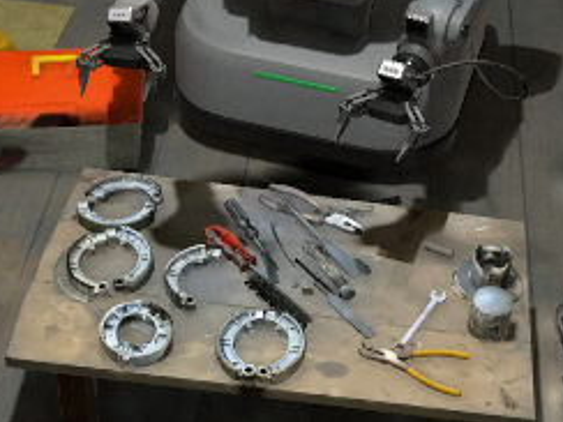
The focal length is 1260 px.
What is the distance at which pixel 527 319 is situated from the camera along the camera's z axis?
6.168 ft

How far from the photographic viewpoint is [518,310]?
6.213 feet

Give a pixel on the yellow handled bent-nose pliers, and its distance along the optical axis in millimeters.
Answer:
(384, 356), 1799 millimeters

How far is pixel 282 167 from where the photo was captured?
251.0cm

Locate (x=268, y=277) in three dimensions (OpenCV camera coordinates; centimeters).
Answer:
(-2.0, 10.1, 191.6)

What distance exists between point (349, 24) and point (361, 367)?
82.0 centimetres

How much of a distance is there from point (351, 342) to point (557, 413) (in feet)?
1.39

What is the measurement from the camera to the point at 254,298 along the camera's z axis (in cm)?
188.6

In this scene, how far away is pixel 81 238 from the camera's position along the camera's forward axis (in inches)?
76.11

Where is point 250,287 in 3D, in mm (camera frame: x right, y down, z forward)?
(-47, 114, 1902)

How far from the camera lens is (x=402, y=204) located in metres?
2.43

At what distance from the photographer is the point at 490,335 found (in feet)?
6.01

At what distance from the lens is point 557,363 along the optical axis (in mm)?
2125
